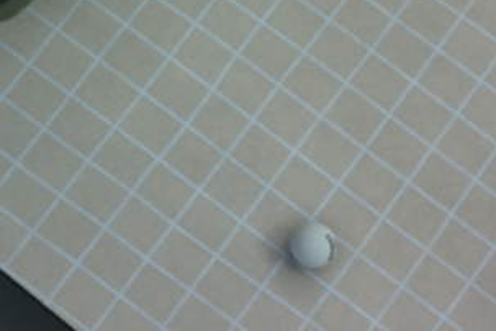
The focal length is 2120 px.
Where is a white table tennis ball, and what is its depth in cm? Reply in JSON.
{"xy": [311, 246], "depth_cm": 186.6}
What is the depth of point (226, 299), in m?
1.890
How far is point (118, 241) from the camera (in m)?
1.905
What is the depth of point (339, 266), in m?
1.900
